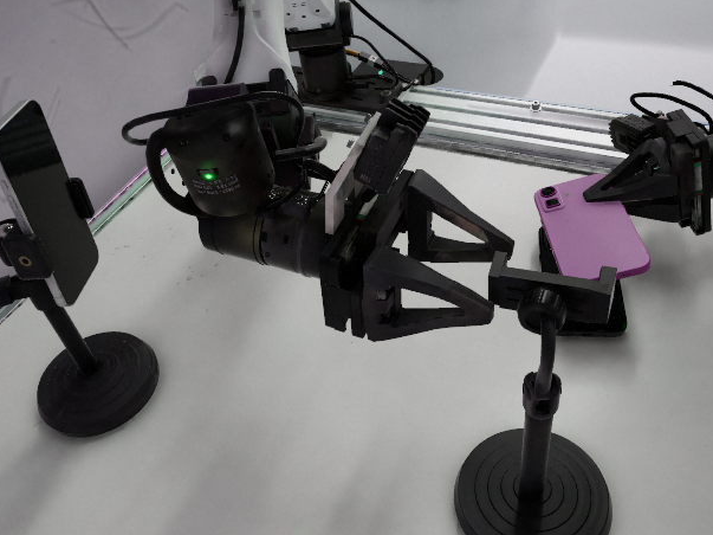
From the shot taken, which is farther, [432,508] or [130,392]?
[130,392]

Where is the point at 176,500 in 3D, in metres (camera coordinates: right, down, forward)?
(-0.146, 0.189, 0.569)

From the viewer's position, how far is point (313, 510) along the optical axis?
548mm

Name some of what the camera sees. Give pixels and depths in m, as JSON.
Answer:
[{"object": "phone", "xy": [49, 185], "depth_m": 0.516}]

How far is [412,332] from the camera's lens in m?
0.44

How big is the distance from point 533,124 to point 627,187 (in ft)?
0.79

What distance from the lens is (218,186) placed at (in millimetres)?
420

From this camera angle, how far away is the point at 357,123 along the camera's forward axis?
946 millimetres

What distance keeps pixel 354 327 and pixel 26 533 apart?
0.34 meters

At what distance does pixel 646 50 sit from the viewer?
0.96 m

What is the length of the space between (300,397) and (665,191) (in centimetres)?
37.1

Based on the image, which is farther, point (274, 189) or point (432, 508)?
point (432, 508)

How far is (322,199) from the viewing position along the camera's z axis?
0.46m

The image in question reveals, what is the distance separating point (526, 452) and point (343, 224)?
0.650ft

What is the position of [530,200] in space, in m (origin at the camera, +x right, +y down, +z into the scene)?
(0.192, -0.074, 0.777)

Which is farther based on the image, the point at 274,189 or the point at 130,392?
the point at 130,392

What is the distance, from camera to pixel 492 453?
543 mm

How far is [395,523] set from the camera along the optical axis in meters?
0.53
